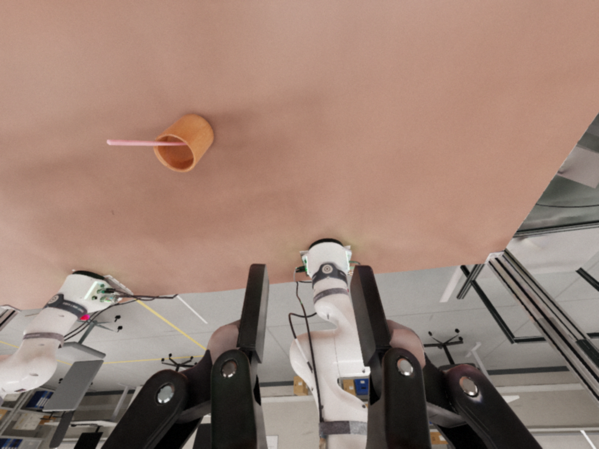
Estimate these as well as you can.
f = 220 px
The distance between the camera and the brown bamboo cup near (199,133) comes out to 476 millimetres.
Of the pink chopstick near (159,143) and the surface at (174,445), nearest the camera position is the surface at (174,445).
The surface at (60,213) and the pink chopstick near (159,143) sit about 602 millimetres from each other.
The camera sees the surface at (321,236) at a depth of 791 millimetres.
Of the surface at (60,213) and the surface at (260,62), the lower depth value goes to the surface at (260,62).
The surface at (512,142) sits 559 millimetres from the camera.
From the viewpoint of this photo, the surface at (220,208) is 702 millimetres away.
